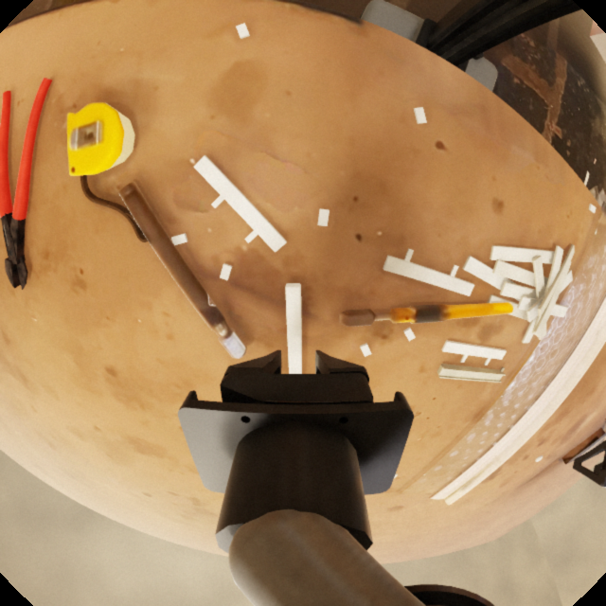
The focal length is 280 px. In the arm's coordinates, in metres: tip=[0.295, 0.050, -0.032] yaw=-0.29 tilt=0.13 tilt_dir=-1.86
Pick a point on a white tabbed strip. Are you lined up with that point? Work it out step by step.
White tabbed strip: at (445, 283)
Where the gripper would land: (298, 345)
Error right in the image ≈ 0.118 m
Error up in the image ≈ 0.054 m
Image right, in the arm's axes = (cos(yaw), sin(yaw)) = (cos(-0.29), sin(-0.29)) = (0.958, -0.286)
Image up, in the arm's axes = (-sin(yaw), cos(yaw)) = (0.286, 0.958)
Move = error right × image right + error up × image up = 0.118 × (0.958, -0.286) + 0.054 × (0.286, 0.958) = (0.128, 0.018) m
Target = tip + move = (0.295, 0.050) + (0.128, 0.018) = (0.423, 0.068) m
Length of the move = √(0.128² + 0.018²) = 0.129 m
Lined up (within 0.02 m)? 0.129 ≥ 0.02, so no
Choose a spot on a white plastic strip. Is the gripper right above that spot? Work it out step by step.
White plastic strip: at (294, 303)
Where the gripper would land: (298, 345)
Error right in the image ≈ -0.004 m
Error up in the image ≈ 0.037 m
Image right, in the arm's axes = (cos(yaw), sin(yaw)) = (cos(-0.29), sin(-0.29)) = (0.958, -0.286)
Image up, in the arm's axes = (-sin(yaw), cos(yaw)) = (0.286, 0.958)
Move = error right × image right + error up × image up = -0.004 × (0.958, -0.286) + 0.037 × (0.286, 0.958) = (0.007, 0.037) m
Target = tip + move = (0.295, 0.050) + (0.007, 0.037) = (0.302, 0.087) m
Length of the move = √(0.007² + 0.037²) = 0.038 m
Lined up (within 0.02 m)? 0.038 ≥ 0.02, so no
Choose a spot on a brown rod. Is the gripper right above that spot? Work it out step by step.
Brown rod: at (209, 309)
Where the gripper would land: (298, 345)
Error right in the image ≈ -0.068 m
Error up in the image ≈ 0.035 m
Image right, in the arm's axes = (cos(yaw), sin(yaw)) = (cos(-0.29), sin(-0.29)) = (0.958, -0.286)
Image up, in the arm's axes = (-sin(yaw), cos(yaw)) = (0.286, 0.958)
Move = error right × image right + error up × image up = -0.068 × (0.958, -0.286) + 0.035 × (0.286, 0.958) = (-0.055, 0.053) m
Target = tip + move = (0.295, 0.050) + (-0.055, 0.053) = (0.240, 0.103) m
Length of the move = √((-0.055)² + 0.053²) = 0.076 m
Lined up (within 0.02 m)? 0.076 ≥ 0.02, so no
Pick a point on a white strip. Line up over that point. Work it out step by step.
White strip: at (258, 228)
Where the gripper would land: (298, 345)
Error right in the image ≈ -0.028 m
Error up in the image ≈ 0.094 m
Image right, in the arm's axes = (cos(yaw), sin(yaw)) = (cos(-0.29), sin(-0.29)) = (0.958, -0.286)
Image up, in the arm's axes = (-sin(yaw), cos(yaw)) = (0.286, 0.958)
Move = error right × image right + error up × image up = -0.028 × (0.958, -0.286) + 0.094 × (0.286, 0.958) = (0.000, 0.098) m
Target = tip + move = (0.295, 0.050) + (0.000, 0.098) = (0.295, 0.148) m
Length of the move = √(0.000² + 0.098²) = 0.098 m
Lined up before moving (within 0.02 m)? 0.098 ≥ 0.02, so no
